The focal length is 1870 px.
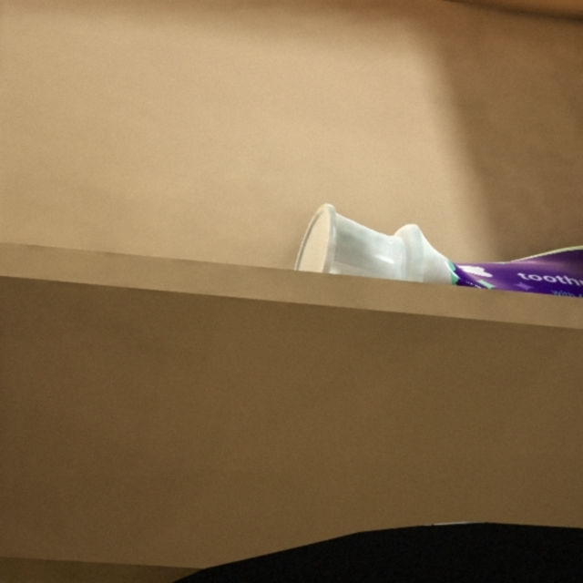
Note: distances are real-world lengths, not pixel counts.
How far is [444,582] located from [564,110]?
579 mm

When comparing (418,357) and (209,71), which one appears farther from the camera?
(209,71)

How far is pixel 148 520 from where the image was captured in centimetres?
41.5

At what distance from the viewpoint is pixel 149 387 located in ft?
1.270

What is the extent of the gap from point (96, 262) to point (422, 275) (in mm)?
118

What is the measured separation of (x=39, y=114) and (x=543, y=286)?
153 mm

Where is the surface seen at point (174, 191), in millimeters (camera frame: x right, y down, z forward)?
(-32, -28, 516)

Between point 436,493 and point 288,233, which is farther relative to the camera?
point 288,233

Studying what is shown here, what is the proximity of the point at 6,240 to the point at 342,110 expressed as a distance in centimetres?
12.5

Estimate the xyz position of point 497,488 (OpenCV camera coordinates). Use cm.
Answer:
(4.6, 4.4, 42.1)

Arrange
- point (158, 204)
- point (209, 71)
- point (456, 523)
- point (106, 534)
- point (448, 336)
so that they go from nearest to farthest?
point (456, 523) < point (448, 336) < point (106, 534) < point (158, 204) < point (209, 71)

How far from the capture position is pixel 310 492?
415mm

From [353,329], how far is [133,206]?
14.1cm

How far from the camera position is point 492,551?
0.019 m

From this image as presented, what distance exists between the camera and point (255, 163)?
1.751ft

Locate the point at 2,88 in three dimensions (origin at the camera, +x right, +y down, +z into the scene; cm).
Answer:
(-8.3, -5.8, 53.4)

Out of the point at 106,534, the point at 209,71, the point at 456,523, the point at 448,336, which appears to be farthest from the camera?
the point at 209,71

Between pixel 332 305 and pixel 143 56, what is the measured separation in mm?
205

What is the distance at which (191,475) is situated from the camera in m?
0.407

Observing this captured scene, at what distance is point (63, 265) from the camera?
0.368m

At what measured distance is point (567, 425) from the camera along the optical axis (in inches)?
16.09

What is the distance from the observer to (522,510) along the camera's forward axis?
42.7 centimetres

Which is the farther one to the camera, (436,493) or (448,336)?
(436,493)
